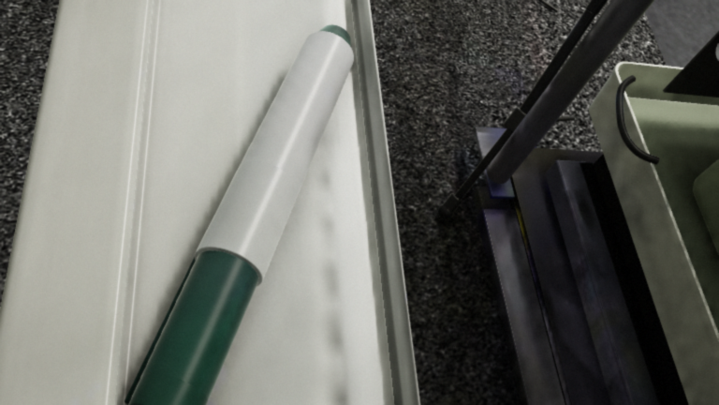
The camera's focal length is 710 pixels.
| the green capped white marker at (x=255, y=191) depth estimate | 0.192 meters |
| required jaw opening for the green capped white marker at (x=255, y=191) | 0.018 meters |
